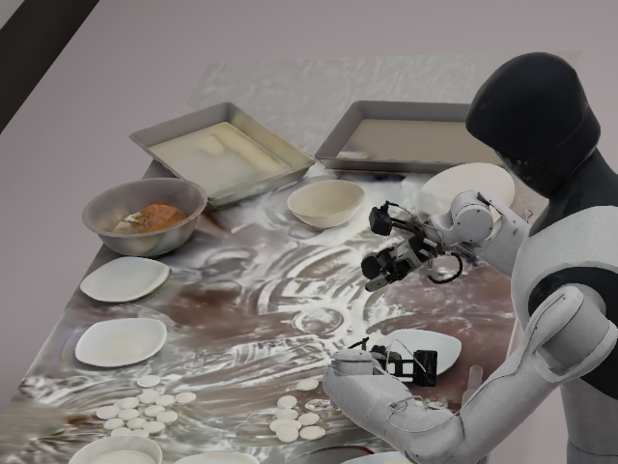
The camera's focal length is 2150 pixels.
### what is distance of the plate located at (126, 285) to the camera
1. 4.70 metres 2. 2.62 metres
1

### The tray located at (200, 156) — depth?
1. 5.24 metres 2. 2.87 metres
1

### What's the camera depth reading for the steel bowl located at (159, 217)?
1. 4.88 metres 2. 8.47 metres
1

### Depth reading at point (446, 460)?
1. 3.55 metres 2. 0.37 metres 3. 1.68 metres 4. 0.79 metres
1

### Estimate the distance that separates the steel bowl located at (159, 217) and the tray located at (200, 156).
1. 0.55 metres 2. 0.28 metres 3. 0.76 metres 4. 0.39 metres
4

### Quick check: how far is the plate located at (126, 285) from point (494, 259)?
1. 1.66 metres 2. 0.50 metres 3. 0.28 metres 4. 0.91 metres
4

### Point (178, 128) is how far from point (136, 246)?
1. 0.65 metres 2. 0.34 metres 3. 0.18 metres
1

